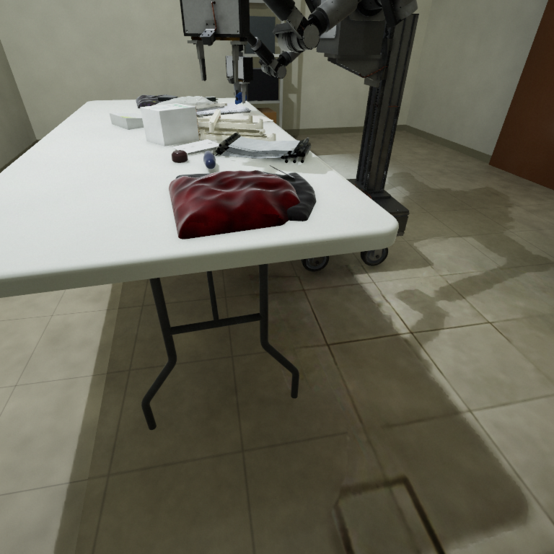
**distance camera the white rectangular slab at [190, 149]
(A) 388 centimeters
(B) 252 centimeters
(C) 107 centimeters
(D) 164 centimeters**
C

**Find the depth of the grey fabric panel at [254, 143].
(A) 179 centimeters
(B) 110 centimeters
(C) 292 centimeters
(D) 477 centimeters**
B

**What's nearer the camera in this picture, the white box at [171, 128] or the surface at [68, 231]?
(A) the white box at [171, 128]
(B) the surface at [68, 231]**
B

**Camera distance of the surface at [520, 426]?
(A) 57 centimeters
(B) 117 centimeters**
B

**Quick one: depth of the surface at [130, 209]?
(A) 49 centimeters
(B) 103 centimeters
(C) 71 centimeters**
C

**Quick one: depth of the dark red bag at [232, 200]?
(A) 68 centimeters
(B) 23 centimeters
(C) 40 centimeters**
A

